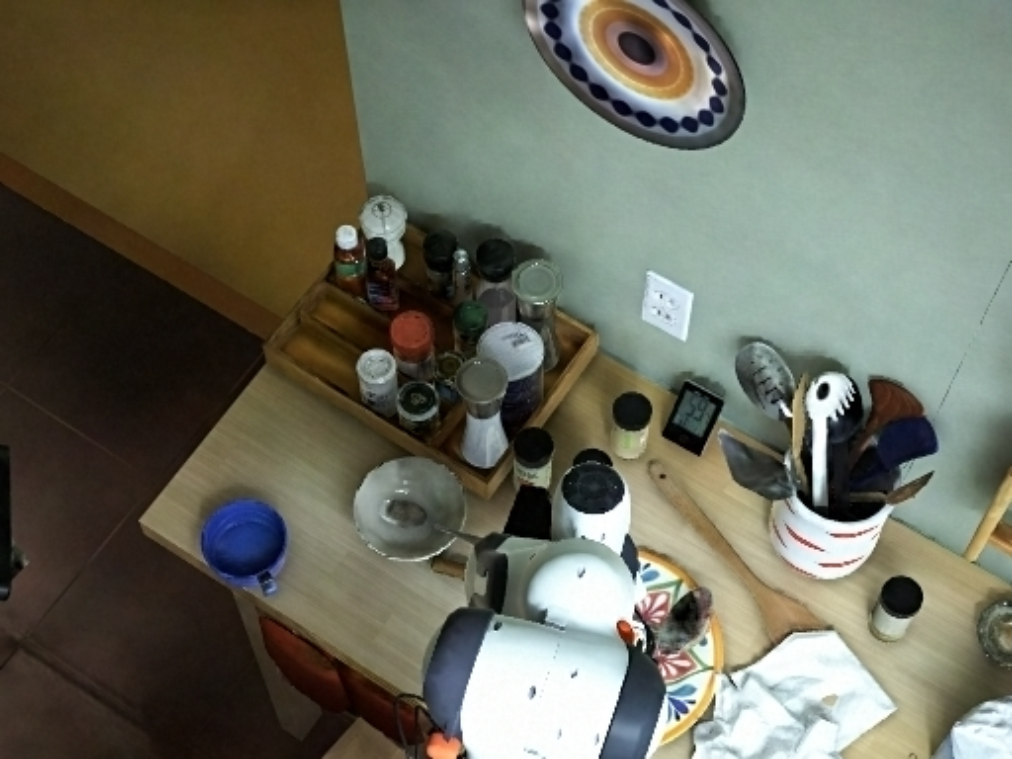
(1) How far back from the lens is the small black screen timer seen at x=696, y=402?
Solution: Maybe 2.37 m.
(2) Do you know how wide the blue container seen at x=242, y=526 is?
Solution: I'd put it at 0.11 m.
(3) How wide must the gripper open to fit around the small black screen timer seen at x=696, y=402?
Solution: Looks like 0.06 m.
